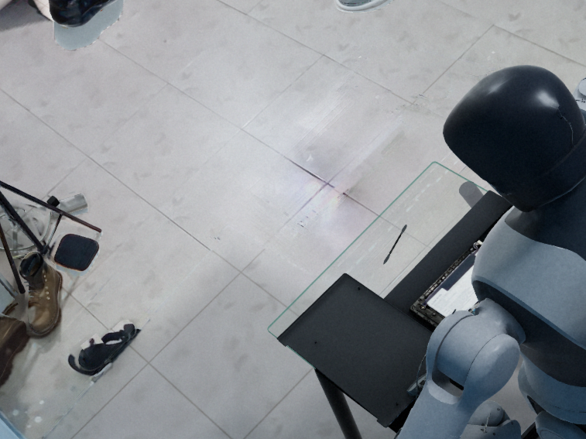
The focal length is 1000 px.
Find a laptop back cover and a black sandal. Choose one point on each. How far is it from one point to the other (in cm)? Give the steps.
Laptop back cover: pixel (396, 345), depth ≈ 226.8 cm
Black sandal: pixel (90, 356), depth ≈ 339.7 cm
Difference in the image plane ≈ 81.9 cm
Depth difference = 339.7 - 226.8 = 112.9 cm
Total distance = √(difference in the image plane² + depth difference²) = √(81.9² + 112.9²) = 139.5 cm
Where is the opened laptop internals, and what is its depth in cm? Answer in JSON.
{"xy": [429, 313], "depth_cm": 229.5}
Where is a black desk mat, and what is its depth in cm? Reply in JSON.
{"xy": [426, 278], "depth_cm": 236.4}
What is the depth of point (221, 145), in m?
3.810
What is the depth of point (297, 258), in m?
3.422
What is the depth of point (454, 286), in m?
2.307
